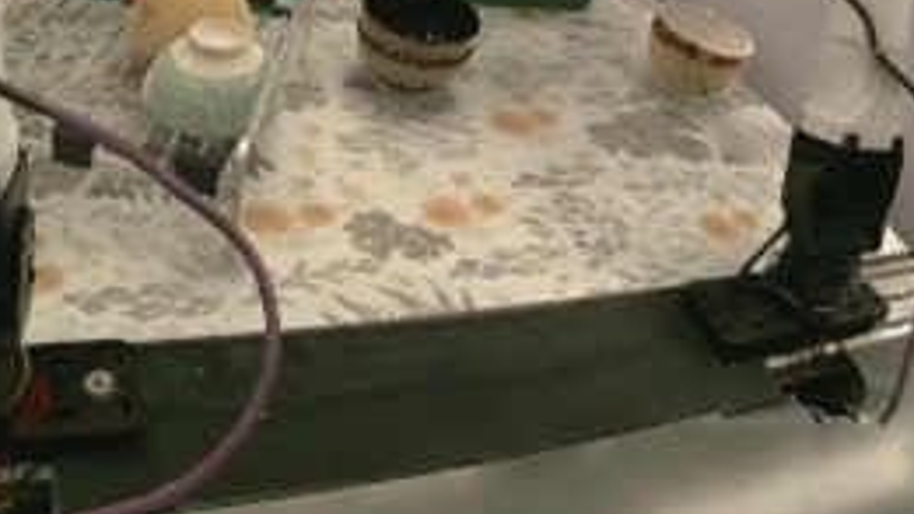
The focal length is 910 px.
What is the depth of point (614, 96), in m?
0.962
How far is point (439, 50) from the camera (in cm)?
79.7
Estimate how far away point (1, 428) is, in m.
0.446
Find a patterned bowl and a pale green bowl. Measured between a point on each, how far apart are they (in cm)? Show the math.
Patterned bowl: pixel (393, 78), depth ≈ 81.8 cm
Pale green bowl: pixel (201, 85), depth ≈ 65.4 cm
Gap across the image ≈ 13.9 cm
Depth gap = 81.8 - 65.4 = 16.4 cm
Distance = √(gap across the image² + depth gap²) = √(13.9² + 16.4²) = 21.5 cm
